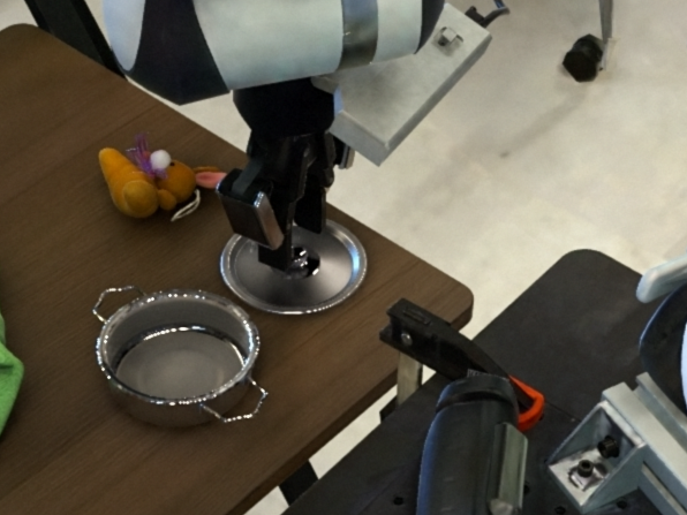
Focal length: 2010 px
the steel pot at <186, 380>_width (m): 0.10
